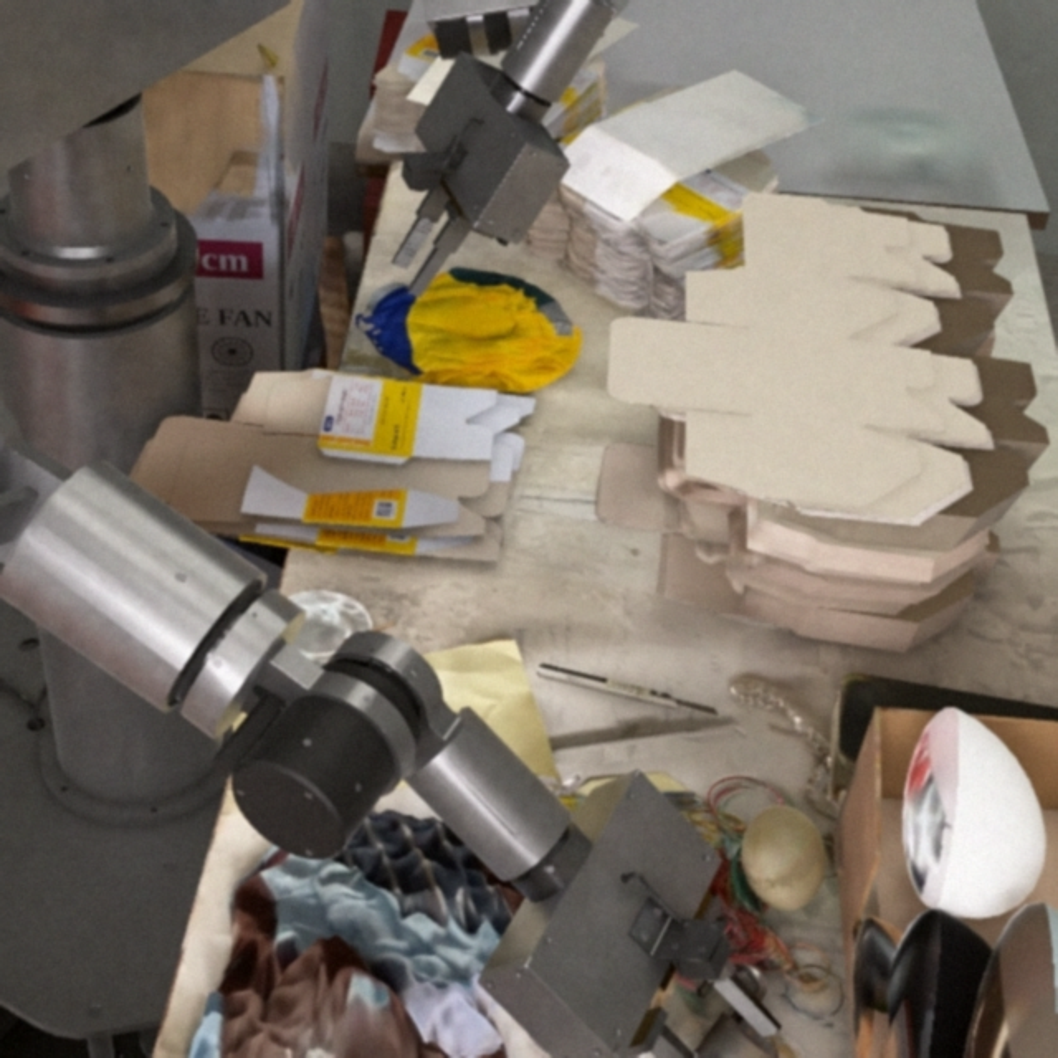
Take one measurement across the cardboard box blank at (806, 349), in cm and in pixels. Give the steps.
Physical size ≈ 23.2 cm
Edge pixels: (610, 329), (932, 362)
Size in pixels = √((932 − 610)² + (362 − 329)²) = 324 px
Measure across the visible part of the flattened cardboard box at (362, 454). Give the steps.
Physical size ≈ 23.2 cm
Edge pixels: (188, 441), (490, 464)
Size in pixels = √((490 − 188)² + (464 − 441)²) = 303 px
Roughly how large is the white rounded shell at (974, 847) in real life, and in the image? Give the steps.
Physical size ≈ 10.9 cm
Edge pixels: (974, 719), (974, 917)
Size in pixels = 917 − 719 = 198 px
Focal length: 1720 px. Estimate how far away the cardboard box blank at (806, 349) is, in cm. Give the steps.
Depth = focal length × physical size ÷ size in pixels = 1720 × 23.2 ÷ 324 = 123.2 cm
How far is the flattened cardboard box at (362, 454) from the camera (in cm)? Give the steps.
Depth = focal length × physical size ÷ size in pixels = 1720 × 23.2 ÷ 303 = 131.7 cm
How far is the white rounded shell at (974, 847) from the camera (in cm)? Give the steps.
Depth = focal length × physical size ÷ size in pixels = 1720 × 10.9 ÷ 198 = 94.7 cm
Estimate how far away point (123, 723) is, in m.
1.554
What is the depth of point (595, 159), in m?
1.511
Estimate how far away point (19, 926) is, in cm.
153.4
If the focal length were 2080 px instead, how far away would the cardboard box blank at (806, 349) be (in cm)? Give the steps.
Depth = focal length × physical size ÷ size in pixels = 2080 × 23.2 ÷ 324 = 148.9 cm
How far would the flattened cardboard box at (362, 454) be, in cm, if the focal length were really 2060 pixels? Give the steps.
Depth = focal length × physical size ÷ size in pixels = 2060 × 23.2 ÷ 303 = 157.7 cm
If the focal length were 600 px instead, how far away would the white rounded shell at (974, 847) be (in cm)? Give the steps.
Depth = focal length × physical size ÷ size in pixels = 600 × 10.9 ÷ 198 = 33.0 cm
